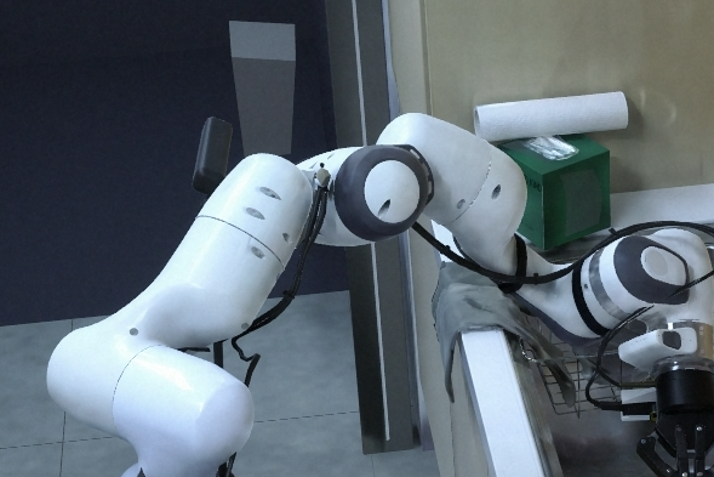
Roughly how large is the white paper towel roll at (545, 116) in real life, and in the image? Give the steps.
Physical size ≈ 22.1 cm
Endpoints: (474, 124), (627, 109)
Size in pixels = √((627 - 474)² + (124 - 109)²) = 154 px
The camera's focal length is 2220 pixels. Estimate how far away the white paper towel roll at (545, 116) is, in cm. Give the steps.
Distance = focal length × physical size / size in pixels = 2220 × 22.1 / 154 = 318.6 cm
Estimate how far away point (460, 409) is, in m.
3.274
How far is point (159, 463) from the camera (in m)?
2.323
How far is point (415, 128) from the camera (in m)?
2.508
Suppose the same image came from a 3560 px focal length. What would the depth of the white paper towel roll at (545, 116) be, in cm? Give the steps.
Distance = focal length × physical size / size in pixels = 3560 × 22.1 / 154 = 510.9 cm
